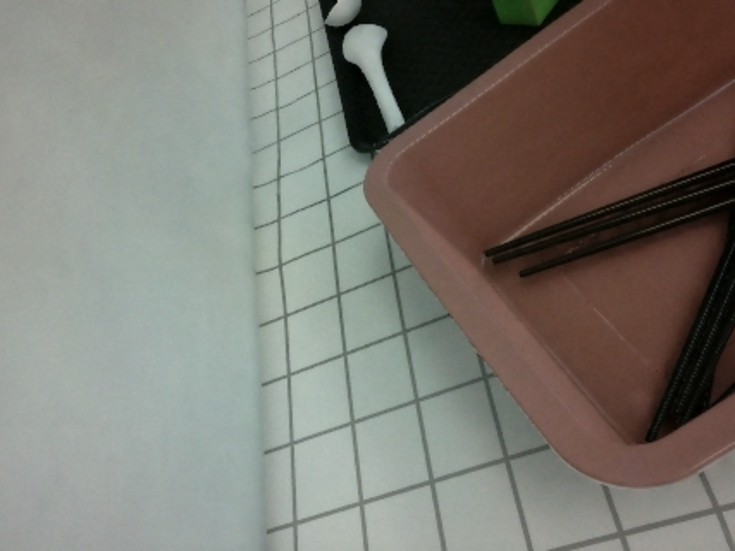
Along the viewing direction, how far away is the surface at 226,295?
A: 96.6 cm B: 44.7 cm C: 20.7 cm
B
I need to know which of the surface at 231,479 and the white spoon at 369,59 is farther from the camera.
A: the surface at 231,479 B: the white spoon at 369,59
B
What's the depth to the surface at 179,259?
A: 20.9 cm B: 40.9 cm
B
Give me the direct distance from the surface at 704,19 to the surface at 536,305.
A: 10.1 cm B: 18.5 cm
B
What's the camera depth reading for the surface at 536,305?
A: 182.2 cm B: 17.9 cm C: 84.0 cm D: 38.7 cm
D
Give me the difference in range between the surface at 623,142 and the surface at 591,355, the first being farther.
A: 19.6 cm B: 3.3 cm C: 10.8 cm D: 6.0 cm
D
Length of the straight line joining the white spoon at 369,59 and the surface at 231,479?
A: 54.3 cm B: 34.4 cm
B
